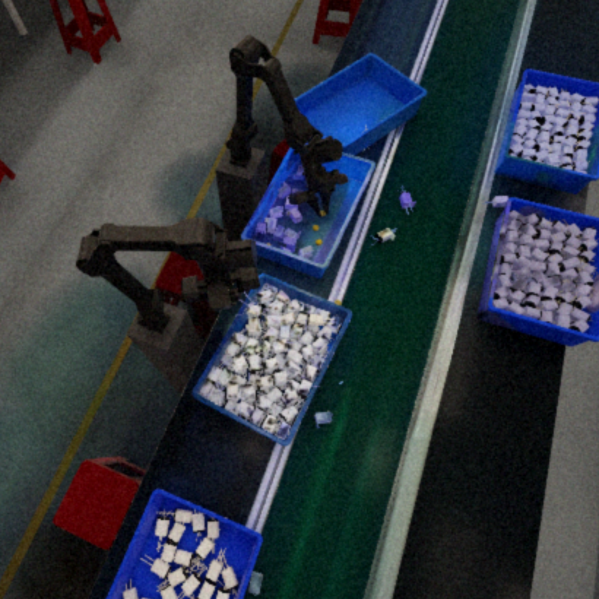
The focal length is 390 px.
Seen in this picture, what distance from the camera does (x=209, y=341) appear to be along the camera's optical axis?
1123 mm

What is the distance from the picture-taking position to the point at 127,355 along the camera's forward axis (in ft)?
5.863

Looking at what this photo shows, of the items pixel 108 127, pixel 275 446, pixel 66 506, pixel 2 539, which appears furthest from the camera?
pixel 108 127

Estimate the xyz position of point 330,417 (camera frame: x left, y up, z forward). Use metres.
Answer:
(-0.078, -0.317, 1.035)

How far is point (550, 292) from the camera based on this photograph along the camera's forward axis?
47.60 inches

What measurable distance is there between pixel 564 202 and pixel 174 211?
173.4 cm

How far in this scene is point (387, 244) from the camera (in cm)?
133.1

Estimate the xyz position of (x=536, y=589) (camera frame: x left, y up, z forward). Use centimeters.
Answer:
(-89.4, -111.6, 153.7)

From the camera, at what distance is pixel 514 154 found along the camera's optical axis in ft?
4.811

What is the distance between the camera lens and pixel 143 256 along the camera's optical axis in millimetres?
2047

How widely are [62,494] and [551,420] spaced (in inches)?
70.99

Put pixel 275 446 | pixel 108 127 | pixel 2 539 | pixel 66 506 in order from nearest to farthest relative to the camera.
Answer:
pixel 275 446 → pixel 66 506 → pixel 2 539 → pixel 108 127

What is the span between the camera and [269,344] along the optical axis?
1058 mm

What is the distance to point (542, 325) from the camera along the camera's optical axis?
114.0cm

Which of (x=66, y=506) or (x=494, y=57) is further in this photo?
(x=494, y=57)

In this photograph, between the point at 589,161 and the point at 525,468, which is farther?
the point at 589,161

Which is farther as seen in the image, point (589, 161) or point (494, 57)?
point (494, 57)

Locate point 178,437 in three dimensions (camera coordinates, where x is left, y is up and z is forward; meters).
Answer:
(0.331, -0.377, 0.988)

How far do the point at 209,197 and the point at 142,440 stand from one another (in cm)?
138.6

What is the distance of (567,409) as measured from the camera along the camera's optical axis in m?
1.878

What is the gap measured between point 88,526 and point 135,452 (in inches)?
19.57

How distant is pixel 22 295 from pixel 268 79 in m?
1.682

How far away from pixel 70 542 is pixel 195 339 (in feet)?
3.456
